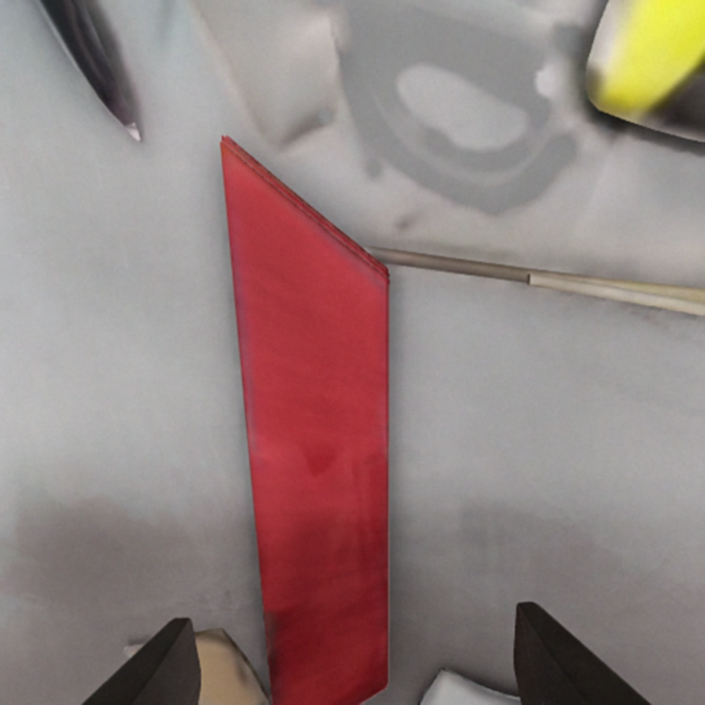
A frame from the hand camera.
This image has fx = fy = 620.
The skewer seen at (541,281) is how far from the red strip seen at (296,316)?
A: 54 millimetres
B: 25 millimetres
A

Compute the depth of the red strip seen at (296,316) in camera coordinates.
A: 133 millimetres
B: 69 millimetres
A

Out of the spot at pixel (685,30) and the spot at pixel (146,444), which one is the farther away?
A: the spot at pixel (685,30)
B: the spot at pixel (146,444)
B

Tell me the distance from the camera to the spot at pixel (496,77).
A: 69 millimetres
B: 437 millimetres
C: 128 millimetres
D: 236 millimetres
C

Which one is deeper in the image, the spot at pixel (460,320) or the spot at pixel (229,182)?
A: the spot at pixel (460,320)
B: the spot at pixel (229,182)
A

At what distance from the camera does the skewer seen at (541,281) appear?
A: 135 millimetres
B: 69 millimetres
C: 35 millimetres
A

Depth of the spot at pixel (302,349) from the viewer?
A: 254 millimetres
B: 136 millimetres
B

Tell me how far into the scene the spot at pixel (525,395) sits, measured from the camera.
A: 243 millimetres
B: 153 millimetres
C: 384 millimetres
B

